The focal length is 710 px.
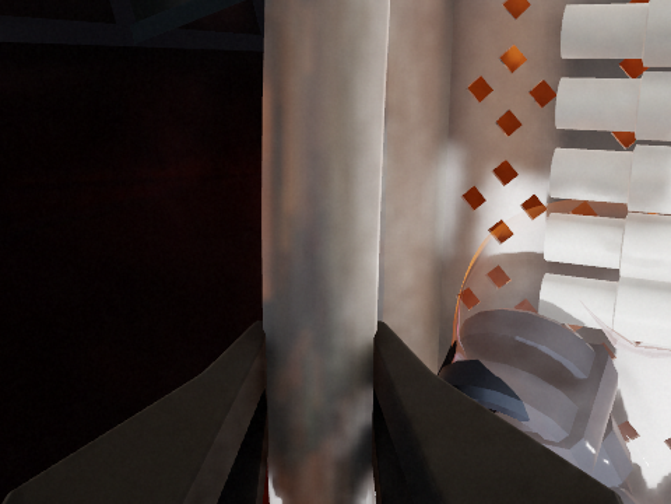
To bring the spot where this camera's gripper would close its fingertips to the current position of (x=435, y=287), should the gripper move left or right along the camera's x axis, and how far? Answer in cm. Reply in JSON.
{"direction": "right", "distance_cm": 3.5}

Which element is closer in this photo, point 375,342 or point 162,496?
point 162,496

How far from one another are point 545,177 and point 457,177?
26 millimetres

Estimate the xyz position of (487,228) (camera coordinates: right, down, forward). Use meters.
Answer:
(0.046, -0.007, 0.217)

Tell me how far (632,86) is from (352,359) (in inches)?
4.21

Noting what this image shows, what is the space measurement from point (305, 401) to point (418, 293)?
0.094 meters

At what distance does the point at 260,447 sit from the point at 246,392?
0.080ft

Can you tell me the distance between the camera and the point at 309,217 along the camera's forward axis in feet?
0.396

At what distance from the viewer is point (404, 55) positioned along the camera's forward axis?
0.608 feet

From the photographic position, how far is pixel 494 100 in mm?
207

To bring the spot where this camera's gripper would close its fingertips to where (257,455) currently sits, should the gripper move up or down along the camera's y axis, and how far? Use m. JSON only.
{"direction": "down", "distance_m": 0.018}

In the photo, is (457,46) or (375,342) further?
(457,46)

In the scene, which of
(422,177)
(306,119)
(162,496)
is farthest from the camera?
(422,177)

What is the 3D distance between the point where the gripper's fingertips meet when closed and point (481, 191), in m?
0.090

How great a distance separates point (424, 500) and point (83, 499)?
38mm

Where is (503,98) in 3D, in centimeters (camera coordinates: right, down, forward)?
(4.9, -4.4, 20.6)

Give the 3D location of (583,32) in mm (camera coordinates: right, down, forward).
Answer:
(62, -55, 179)

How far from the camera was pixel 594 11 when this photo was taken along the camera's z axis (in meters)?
0.178

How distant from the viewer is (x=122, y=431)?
0.291 ft

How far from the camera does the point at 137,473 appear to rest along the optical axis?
78 millimetres

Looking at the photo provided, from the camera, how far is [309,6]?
115 millimetres

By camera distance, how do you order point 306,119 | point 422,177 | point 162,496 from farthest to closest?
point 422,177 > point 306,119 > point 162,496

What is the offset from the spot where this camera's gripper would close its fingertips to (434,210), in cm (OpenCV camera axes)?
(3.4, -3.2, 7.1)

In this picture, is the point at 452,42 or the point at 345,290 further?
the point at 452,42

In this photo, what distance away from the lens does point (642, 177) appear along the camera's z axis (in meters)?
0.179

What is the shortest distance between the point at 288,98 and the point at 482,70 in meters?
0.105

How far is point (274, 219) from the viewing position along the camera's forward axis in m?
0.125
